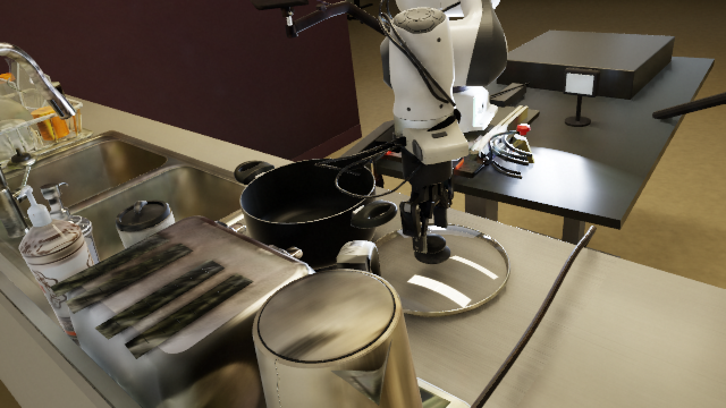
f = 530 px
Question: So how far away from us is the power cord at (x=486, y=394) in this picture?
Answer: ~577 millimetres.

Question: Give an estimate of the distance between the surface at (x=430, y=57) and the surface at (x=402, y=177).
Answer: ~708 millimetres.

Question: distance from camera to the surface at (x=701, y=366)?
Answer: ~653 millimetres.

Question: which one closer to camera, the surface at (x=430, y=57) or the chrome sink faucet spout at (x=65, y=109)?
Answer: The surface at (x=430, y=57).

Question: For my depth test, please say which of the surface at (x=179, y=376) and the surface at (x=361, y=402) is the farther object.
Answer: The surface at (x=179, y=376).

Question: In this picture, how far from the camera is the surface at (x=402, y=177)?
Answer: ~1374 millimetres.

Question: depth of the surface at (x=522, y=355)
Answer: ~701 millimetres.

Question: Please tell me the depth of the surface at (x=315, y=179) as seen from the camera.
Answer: ~1084 millimetres.

